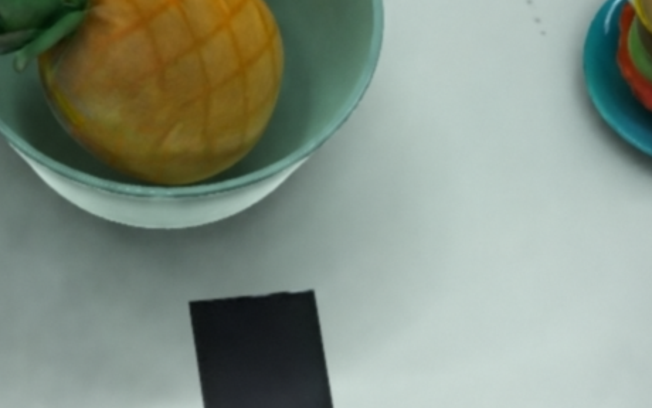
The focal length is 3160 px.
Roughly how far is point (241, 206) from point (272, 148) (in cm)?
5.0

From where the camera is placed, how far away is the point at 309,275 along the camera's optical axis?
1.260m

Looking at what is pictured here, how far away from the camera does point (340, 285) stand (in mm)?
1258

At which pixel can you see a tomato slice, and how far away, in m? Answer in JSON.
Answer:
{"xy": [647, 98], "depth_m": 1.280}

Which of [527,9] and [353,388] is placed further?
[527,9]

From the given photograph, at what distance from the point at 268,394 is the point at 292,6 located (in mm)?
161

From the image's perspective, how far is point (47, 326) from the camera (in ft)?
4.070

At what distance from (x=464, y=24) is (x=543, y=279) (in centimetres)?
12.5

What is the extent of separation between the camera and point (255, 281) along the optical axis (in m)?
1.257

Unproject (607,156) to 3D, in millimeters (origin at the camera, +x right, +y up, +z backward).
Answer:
(115, 19, -1297)

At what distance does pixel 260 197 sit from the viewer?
1.231 m

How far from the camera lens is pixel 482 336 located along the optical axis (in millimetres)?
1250

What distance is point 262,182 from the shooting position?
1188 mm

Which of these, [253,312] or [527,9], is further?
[527,9]

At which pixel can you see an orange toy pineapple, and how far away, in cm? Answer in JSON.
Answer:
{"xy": [135, 33], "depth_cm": 119.0}

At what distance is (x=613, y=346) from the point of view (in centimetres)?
125.2

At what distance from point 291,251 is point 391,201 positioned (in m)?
0.047

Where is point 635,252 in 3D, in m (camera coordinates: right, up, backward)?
(0.125, -0.020, -1.274)
